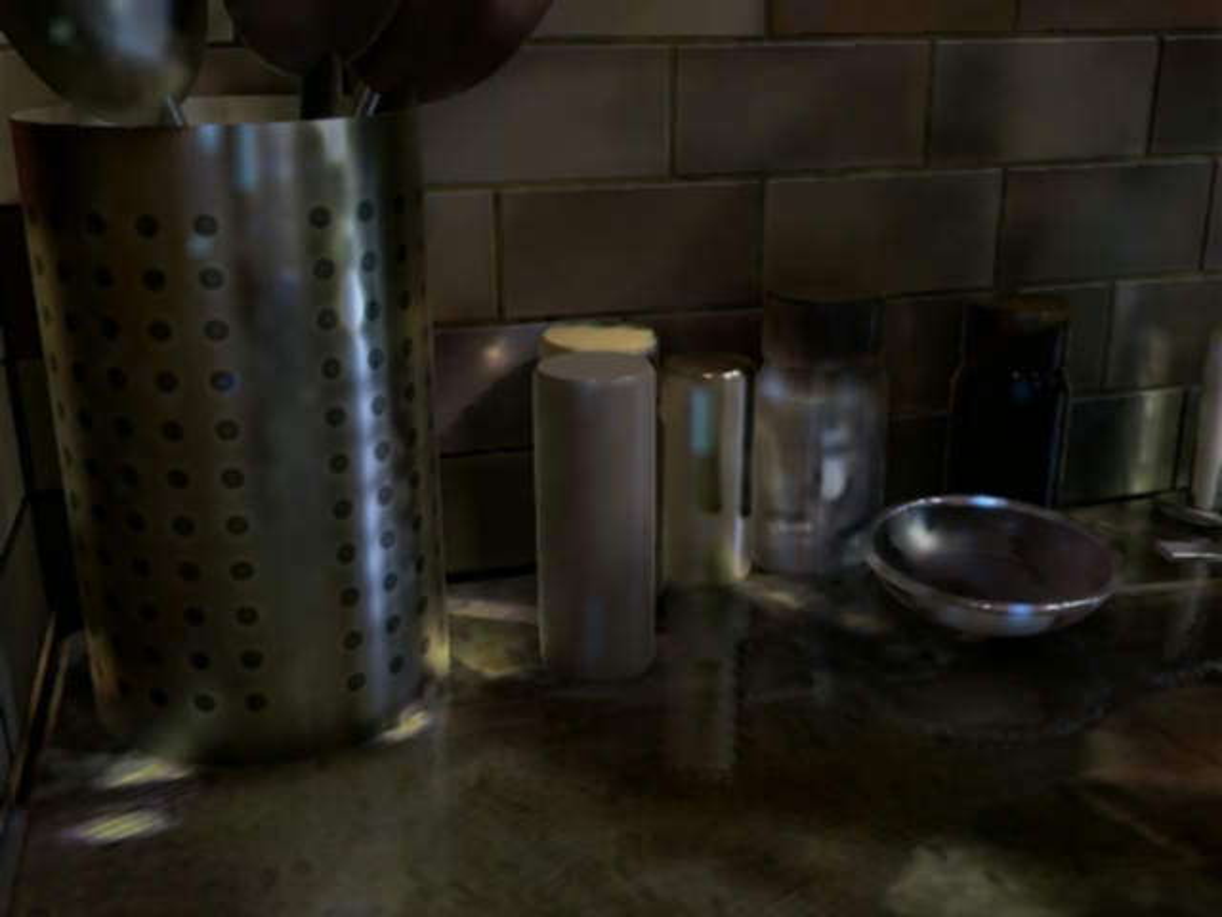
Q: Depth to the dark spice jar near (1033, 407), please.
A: 50.4cm
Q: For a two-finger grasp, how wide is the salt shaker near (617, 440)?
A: 3.7cm
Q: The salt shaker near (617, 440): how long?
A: 10.6cm
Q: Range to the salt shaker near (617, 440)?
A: 40.4cm
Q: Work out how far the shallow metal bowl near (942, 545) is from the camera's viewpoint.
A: 50.4cm
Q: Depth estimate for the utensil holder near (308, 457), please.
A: 36.3cm
